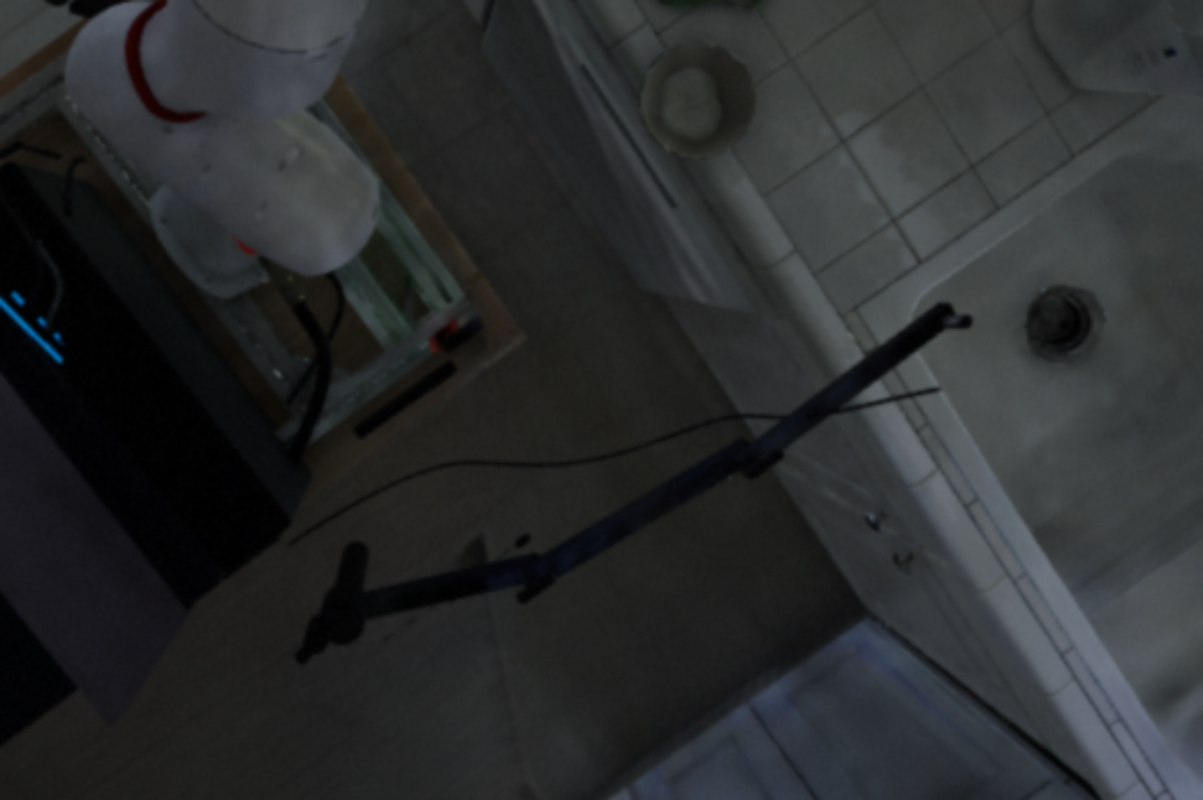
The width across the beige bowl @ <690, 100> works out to 12 centimeters.
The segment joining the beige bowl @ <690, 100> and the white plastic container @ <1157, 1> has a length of 45 centimeters.
